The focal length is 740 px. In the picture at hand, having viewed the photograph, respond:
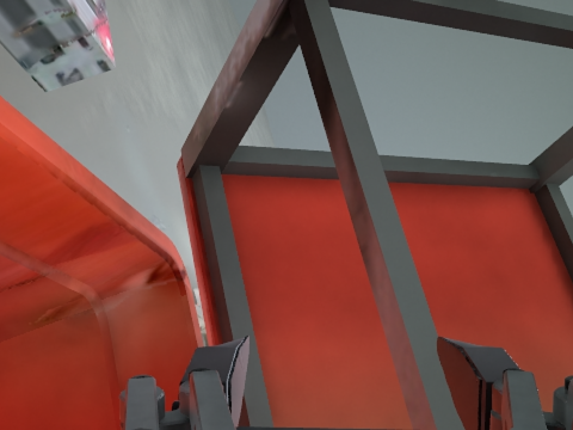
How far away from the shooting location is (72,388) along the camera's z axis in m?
0.584

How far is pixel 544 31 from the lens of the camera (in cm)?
51.4

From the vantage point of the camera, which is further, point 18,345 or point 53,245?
point 18,345

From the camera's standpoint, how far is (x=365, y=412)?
0.527 metres

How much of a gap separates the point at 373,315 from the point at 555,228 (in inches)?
9.50

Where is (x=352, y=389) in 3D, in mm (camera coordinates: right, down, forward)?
(47, 125, 532)

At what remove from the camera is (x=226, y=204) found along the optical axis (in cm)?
54.9

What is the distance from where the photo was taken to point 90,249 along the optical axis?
0.533 meters

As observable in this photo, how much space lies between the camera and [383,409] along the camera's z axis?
0.534m

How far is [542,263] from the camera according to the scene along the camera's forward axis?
684 millimetres

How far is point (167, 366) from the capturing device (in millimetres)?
593

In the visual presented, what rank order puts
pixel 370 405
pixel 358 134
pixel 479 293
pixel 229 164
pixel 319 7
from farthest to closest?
pixel 479 293, pixel 229 164, pixel 370 405, pixel 319 7, pixel 358 134

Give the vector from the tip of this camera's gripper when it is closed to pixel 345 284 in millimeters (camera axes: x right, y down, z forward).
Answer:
(28, 13, 343)

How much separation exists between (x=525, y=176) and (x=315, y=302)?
27.9 centimetres

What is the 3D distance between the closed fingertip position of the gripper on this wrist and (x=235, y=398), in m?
0.055

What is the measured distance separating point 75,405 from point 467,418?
1.480ft

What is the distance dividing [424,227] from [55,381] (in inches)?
12.97

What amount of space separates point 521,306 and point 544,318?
2.5cm

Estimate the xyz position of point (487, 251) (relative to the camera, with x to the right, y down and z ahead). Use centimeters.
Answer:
(18.0, 3.3, 66.3)

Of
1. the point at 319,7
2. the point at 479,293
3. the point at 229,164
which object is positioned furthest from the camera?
the point at 479,293

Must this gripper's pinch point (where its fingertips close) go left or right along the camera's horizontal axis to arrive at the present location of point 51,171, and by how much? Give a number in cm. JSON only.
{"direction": "left", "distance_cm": 15.2}

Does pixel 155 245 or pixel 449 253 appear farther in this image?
pixel 449 253

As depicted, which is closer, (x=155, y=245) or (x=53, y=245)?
(x=53, y=245)

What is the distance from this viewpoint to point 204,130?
0.535 metres

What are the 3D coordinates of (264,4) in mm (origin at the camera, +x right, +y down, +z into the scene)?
(-13, -127, 448)

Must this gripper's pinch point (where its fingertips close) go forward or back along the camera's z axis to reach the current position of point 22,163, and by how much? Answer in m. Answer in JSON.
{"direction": "forward", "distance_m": 0.171}

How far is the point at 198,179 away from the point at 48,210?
0.418ft
